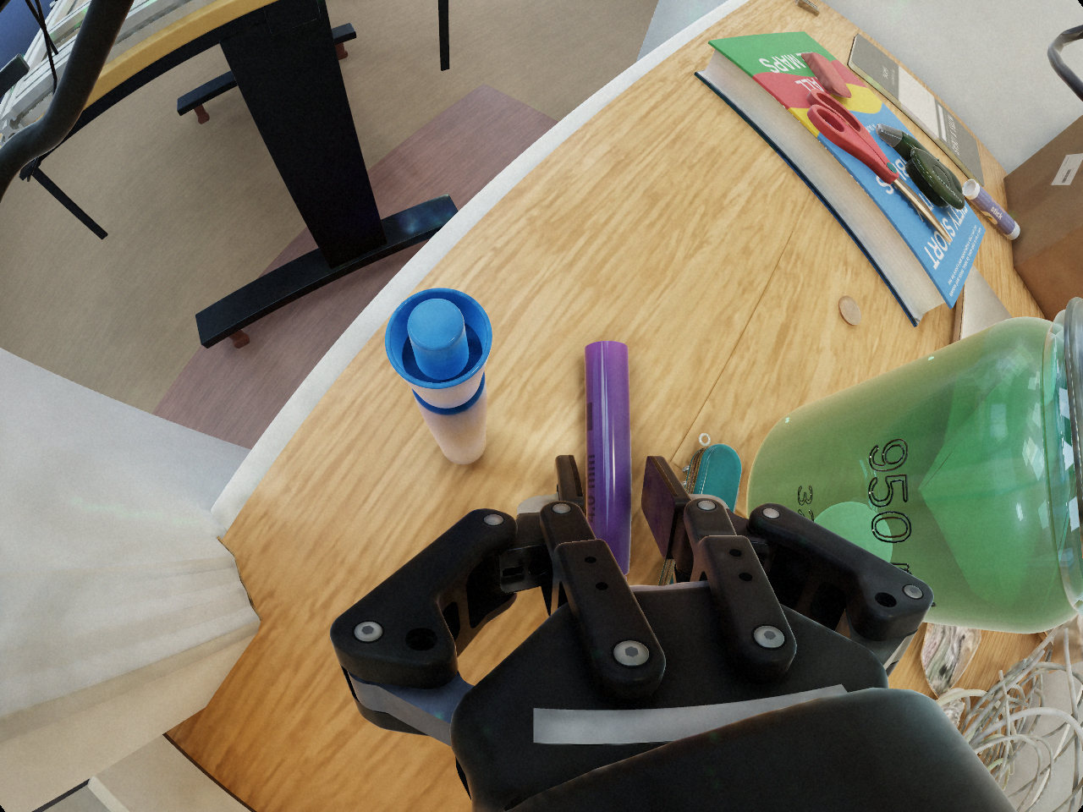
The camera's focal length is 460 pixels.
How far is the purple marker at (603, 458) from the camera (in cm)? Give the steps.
Actual span ≈ 1.7 cm
Edges: (586, 458), (631, 458)
Apparent span = 631 - 586 = 45 px
Depth = focal length · actual span / apparent span = 460 · 1.7 / 45 = 17.4 cm
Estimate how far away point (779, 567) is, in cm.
12.3
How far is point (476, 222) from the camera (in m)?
0.22
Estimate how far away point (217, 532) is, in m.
0.16
